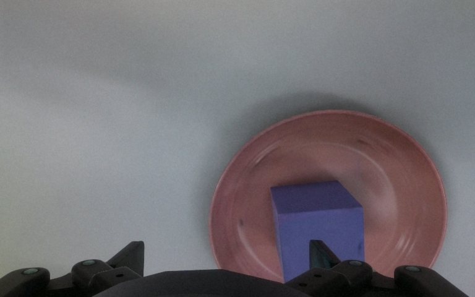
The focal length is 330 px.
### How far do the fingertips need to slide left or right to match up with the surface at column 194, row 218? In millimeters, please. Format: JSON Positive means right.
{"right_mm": -34}

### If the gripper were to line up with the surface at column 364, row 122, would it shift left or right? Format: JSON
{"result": "right"}

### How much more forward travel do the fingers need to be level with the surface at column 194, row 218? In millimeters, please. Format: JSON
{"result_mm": 122}

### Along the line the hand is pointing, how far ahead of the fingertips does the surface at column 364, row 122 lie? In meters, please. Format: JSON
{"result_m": 0.076}

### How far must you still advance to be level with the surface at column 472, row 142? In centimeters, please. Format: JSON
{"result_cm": 10.1}

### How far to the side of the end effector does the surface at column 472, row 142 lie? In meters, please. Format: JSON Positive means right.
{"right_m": 0.211}

